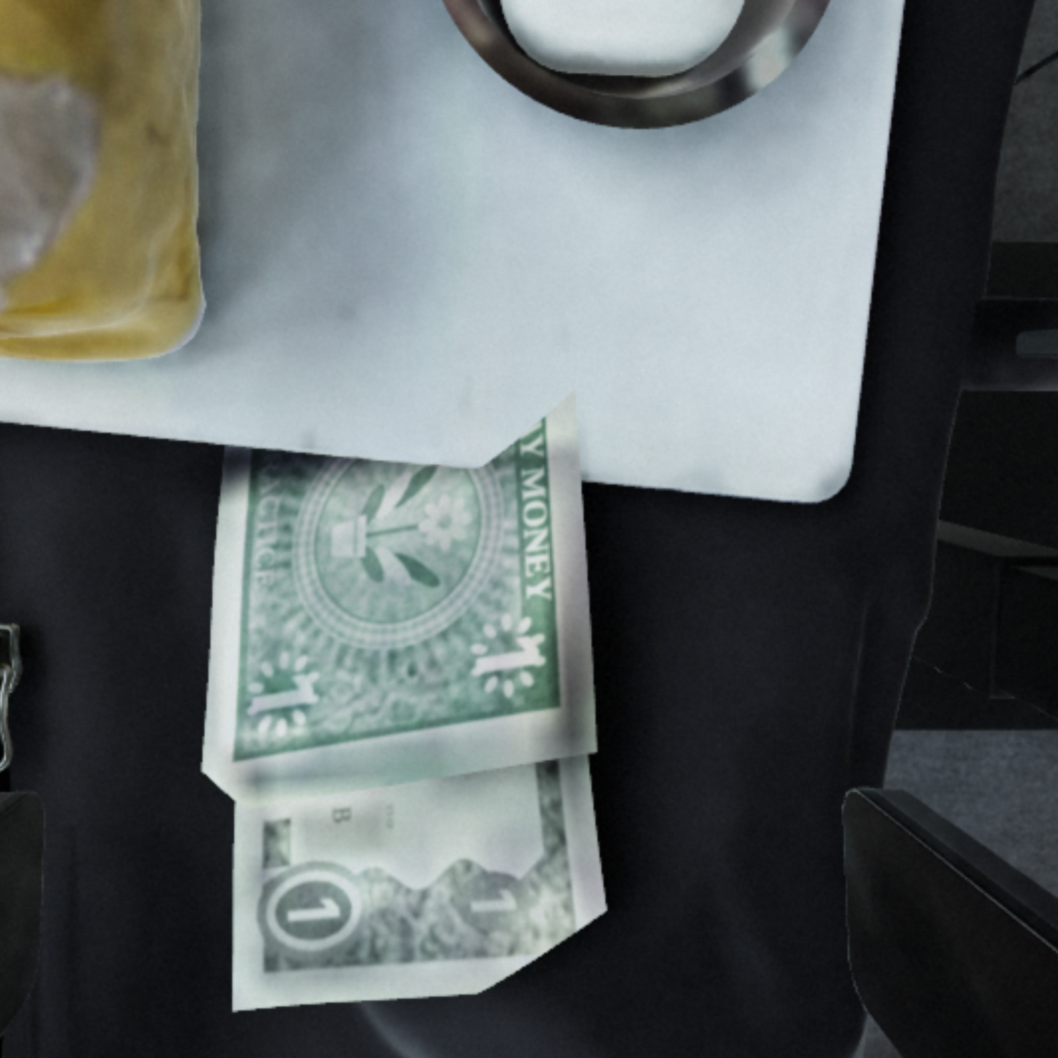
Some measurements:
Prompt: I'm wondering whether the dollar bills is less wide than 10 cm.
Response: Yes.

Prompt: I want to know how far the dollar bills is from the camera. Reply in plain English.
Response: Maybe 14.6 cm.

